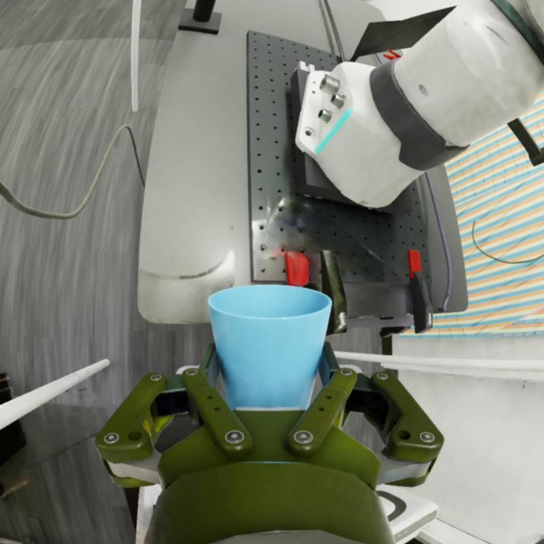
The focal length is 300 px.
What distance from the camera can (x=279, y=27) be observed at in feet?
1.48

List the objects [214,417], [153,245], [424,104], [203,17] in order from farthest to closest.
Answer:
[203,17] > [153,245] > [424,104] > [214,417]

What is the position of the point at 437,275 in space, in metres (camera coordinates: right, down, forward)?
(0.285, 0.002, 0.458)

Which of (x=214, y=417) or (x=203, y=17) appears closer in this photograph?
(x=214, y=417)

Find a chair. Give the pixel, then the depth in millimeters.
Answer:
[1, 493], 674 millimeters

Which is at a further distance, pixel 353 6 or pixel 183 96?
pixel 353 6

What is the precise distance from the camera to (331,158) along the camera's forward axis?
1.033 feet

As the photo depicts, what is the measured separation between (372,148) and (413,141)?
1.89 inches

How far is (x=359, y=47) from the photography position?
0.35 m

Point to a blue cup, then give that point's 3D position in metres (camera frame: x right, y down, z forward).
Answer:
(258, 365), at (-0.007, 0.050, 0.154)

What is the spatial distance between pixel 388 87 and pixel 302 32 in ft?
1.35

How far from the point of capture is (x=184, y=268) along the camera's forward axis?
31.3 cm

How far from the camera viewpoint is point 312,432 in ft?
0.32

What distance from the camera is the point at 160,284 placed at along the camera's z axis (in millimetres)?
300

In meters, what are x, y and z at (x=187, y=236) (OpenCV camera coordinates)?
(-0.094, -0.041, 0.320)

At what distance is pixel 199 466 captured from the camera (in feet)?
0.28

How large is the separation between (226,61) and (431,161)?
34.9cm

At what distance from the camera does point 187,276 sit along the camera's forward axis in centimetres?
31.2

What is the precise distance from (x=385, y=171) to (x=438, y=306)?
10.96 inches
